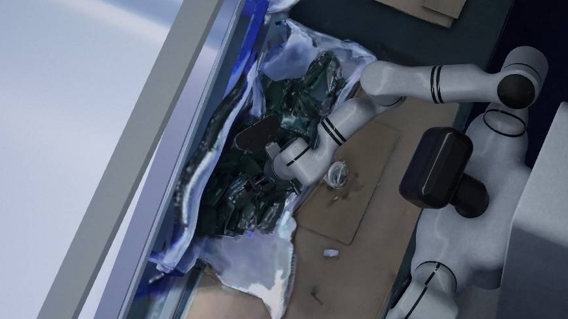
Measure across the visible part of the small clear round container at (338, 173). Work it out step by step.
True size ~ 5.6 cm
Opposite edges: (338, 161), (338, 189)
Size in pixels = 189 - 161 = 28 px
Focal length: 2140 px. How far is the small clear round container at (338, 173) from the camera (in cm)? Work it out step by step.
Distance = focal length * true size / size in pixels = 2140 * 5.6 / 28 = 428.0 cm
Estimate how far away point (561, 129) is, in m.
3.435
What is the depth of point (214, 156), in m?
4.280
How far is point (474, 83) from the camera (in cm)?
389.9
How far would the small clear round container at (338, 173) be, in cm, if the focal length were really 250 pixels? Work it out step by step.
Distance = focal length * true size / size in pixels = 250 * 5.6 / 28 = 50.0 cm
